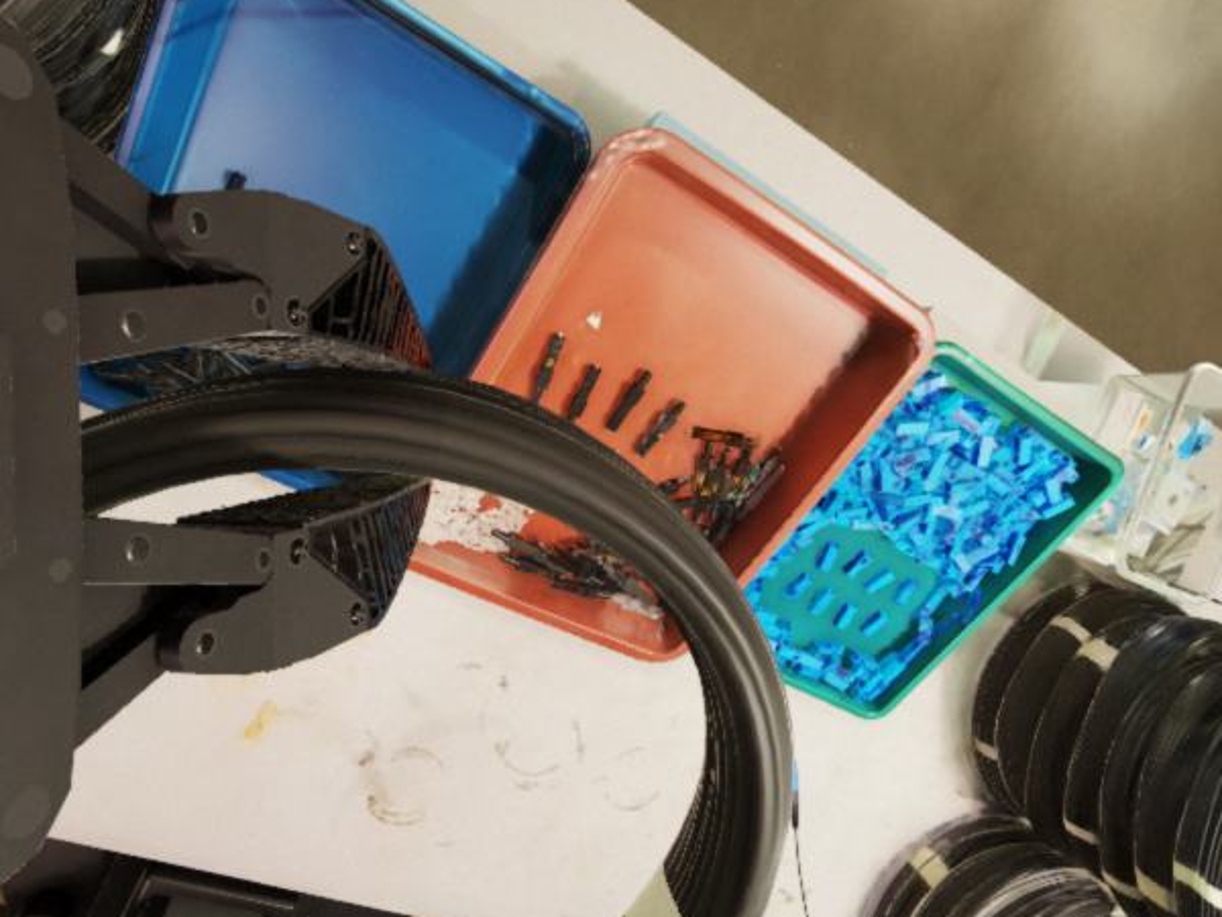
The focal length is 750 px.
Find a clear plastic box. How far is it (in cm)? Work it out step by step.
Position in the image: (1182, 502)
Opposite edges: (1126, 578), (1211, 362)
Size in pixels = √((1211 − 1126)² + (578 − 362)²) = 232 px
True size ≈ 18.3 cm
Distance from the camera = focal length × true size ÷ size in pixels = 750 × 18.3 ÷ 232 = 59.2 cm
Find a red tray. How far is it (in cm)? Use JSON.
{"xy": [752, 363], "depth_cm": 55.6}
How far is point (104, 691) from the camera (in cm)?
9.8
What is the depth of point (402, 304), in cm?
17.1
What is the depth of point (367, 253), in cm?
15.2
